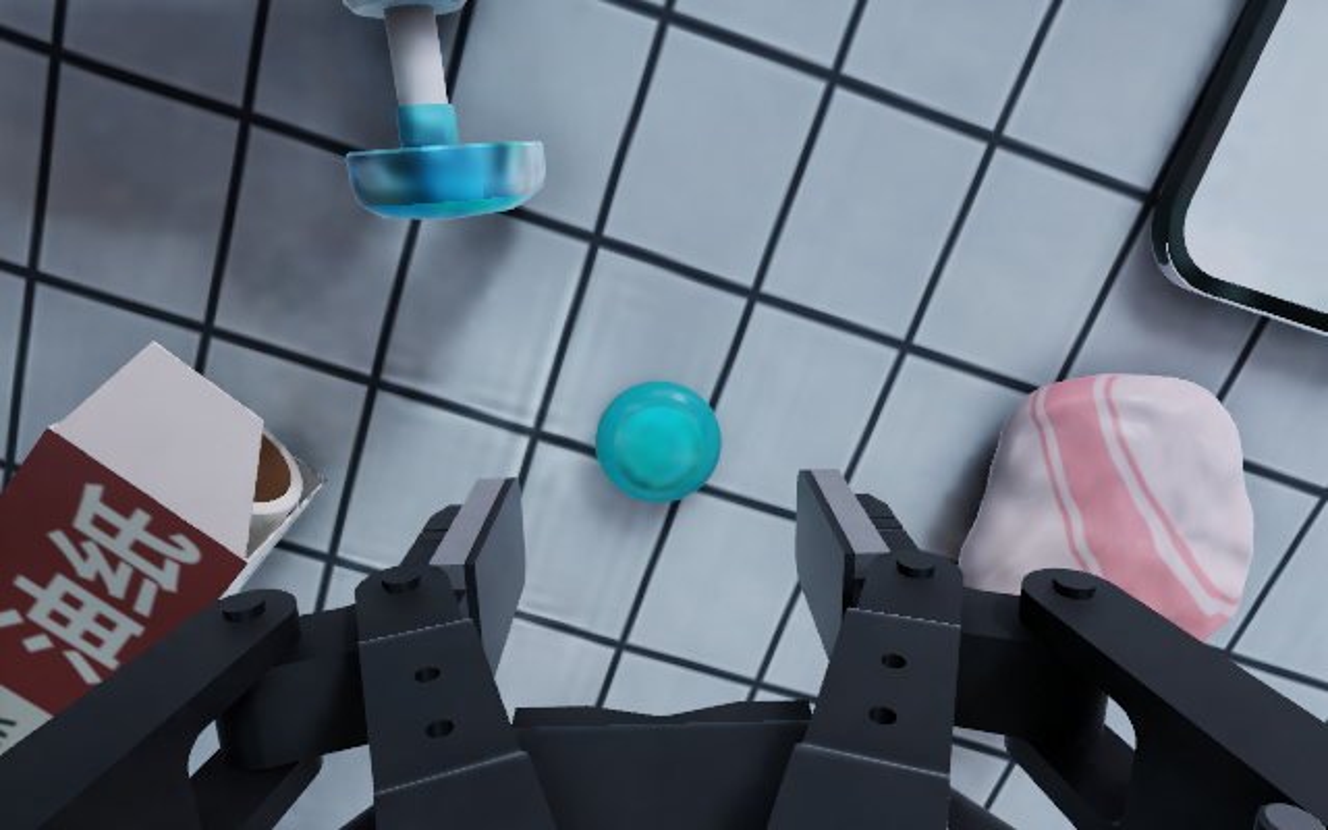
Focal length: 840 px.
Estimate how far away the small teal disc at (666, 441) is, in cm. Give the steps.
True span ≈ 2.9 cm
Edge pixels: (596, 441), (721, 441)
Span in the image = 721 - 596 = 125 px
Depth = focal length × true span / span in the image = 840 × 2.9 / 125 = 19.5 cm
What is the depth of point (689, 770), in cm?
7.8
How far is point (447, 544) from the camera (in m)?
0.12
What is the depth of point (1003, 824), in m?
0.07
